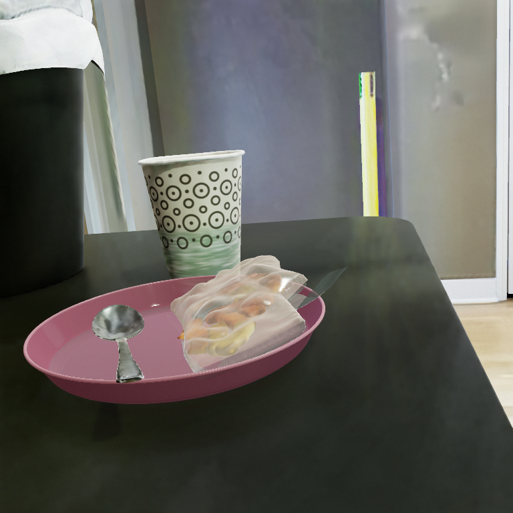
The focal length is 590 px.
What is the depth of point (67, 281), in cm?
58.7
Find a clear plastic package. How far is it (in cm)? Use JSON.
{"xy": [210, 332], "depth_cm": 33.6}
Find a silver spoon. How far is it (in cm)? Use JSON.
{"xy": [109, 325], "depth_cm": 41.5}
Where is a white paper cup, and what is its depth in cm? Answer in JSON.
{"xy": [213, 239], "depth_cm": 47.4}
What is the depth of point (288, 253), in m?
0.612
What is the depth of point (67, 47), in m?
0.519
